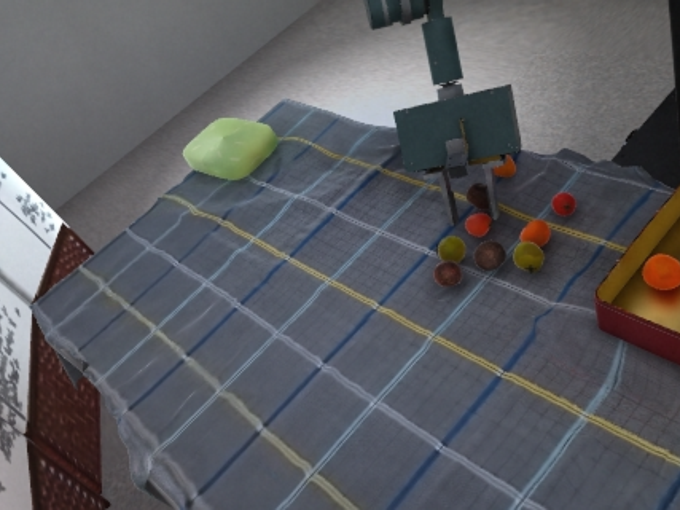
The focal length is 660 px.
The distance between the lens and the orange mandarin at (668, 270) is 0.71 meters.
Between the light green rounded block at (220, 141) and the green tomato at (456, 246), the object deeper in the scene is the light green rounded block.
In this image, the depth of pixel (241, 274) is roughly 1.07 meters.
